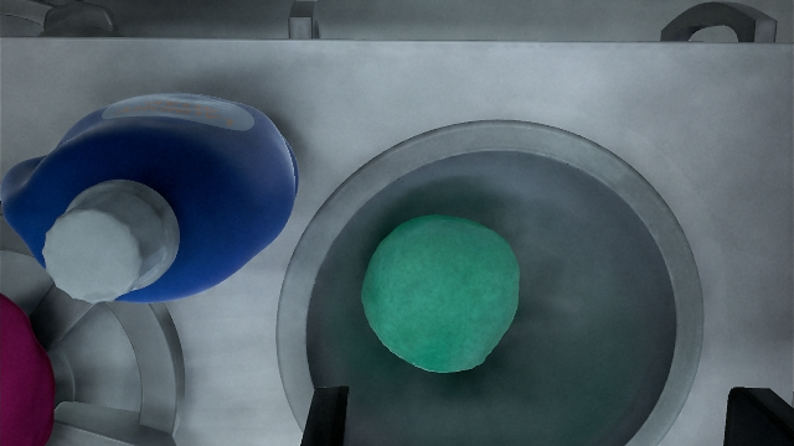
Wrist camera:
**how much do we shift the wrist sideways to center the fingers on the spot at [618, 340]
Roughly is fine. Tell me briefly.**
Best guess: 3 in right.

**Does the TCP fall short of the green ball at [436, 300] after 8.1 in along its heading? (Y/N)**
N

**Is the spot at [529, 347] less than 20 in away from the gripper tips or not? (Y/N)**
Y

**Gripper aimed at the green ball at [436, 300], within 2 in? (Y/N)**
Y

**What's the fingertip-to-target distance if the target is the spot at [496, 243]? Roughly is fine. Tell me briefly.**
Looks like 6 in.

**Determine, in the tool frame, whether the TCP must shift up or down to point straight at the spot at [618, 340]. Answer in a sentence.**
Go down.

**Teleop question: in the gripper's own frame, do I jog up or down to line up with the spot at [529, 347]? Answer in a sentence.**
Move the gripper down.

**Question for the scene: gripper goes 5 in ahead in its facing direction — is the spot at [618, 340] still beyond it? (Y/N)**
Y

